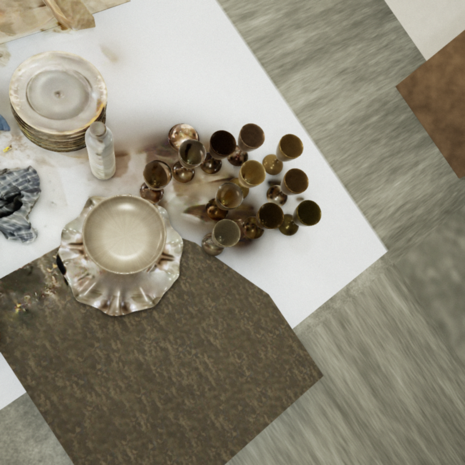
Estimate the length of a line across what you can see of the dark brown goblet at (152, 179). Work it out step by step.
Real size ≈ 7.5 cm
Edge pixels: (143, 175), (165, 186)
Apparent size = √((165 − 143)² + (186 − 175)²) = 25 px
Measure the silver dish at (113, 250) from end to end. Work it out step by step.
Real size ≈ 39.7 cm
Edge pixels: (63, 228), (176, 279)
Apparent size = √((176 − 63)² + (279 − 228)²) = 124 px
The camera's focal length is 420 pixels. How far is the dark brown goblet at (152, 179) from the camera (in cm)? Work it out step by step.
Distance from the camera = focal length × real size ÷ apparent size = 420 × 7.5 ÷ 25 = 126.0 cm
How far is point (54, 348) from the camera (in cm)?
129.4
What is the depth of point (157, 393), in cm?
134.8
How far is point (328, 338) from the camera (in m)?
1.552
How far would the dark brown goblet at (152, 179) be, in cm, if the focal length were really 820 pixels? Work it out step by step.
Distance from the camera = focal length × real size ÷ apparent size = 820 × 7.5 ÷ 25 = 246.0 cm
